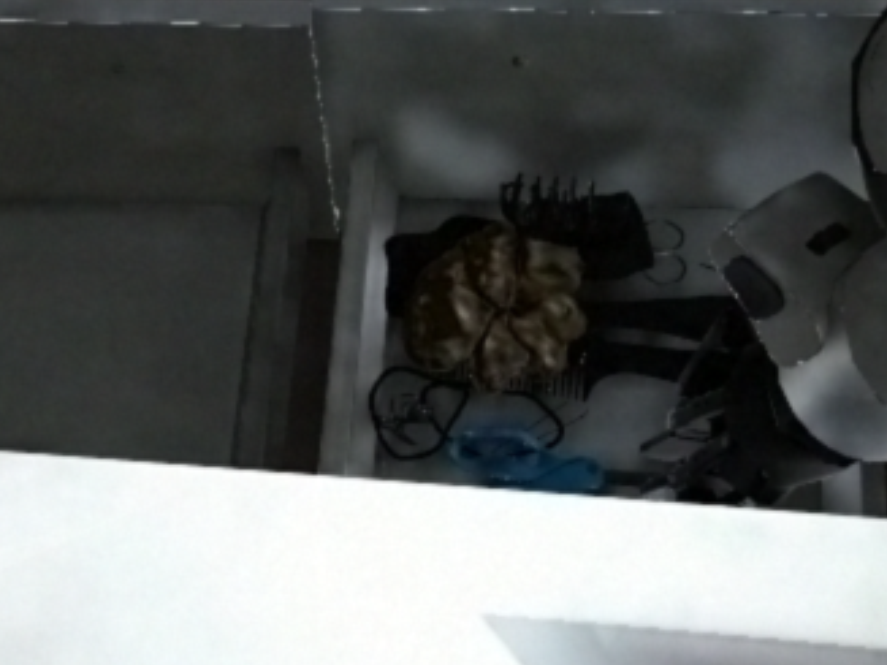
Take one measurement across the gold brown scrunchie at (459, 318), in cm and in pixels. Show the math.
True span: about 9.9 cm
Edges: (418, 274), (569, 339)
Span in the image = sqrt((569 - 418)^2 + (339 - 274)^2) = 164 px
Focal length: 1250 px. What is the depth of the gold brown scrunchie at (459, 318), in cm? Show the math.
Depth = focal length * true span / span in the image = 1250 * 9.9 / 164 = 75.5 cm
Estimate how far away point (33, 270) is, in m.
0.86
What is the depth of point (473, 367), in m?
0.76
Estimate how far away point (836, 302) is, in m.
0.51
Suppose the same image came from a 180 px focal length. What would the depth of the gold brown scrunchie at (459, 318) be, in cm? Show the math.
Depth = focal length * true span / span in the image = 180 * 9.9 / 164 = 10.9 cm
